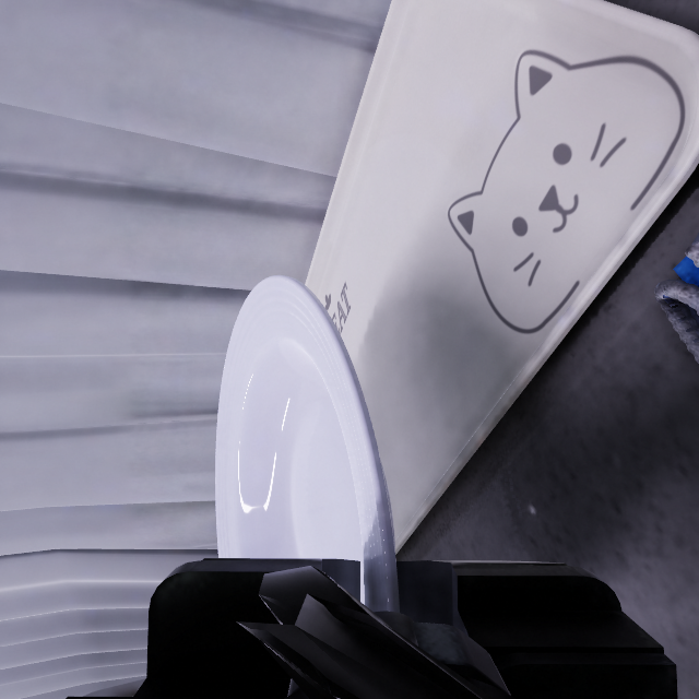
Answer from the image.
Operator: Who's closer to the camera, pixel (x=340, y=250) or pixel (x=642, y=74)?
Robot: Pixel (x=642, y=74).
Operator: Tell me the depth offset from pixel (x=62, y=584) to pixel (x=94, y=648). Roughly is fine.
Robot: 0.22 meters.
Operator: depth of pixel (x=21, y=351)
Roughly is fine.
Robot: 0.48 meters.
Operator: Order pixel (x=609, y=384) and pixel (x=233, y=566) by distance to the camera: which is closest?
Robot: Pixel (x=233, y=566).
